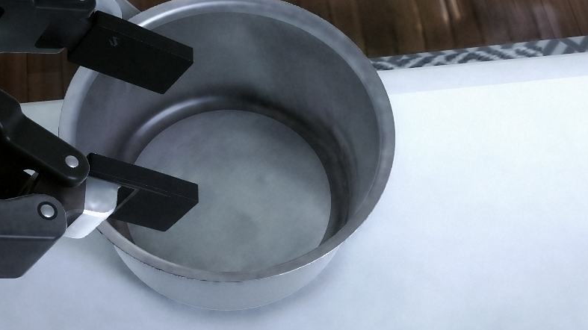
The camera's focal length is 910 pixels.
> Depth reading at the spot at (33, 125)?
266mm
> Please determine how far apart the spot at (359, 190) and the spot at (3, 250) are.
246mm
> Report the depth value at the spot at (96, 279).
474mm
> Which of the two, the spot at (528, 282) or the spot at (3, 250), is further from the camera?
The spot at (528, 282)
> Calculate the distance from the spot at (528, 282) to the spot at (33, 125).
311mm
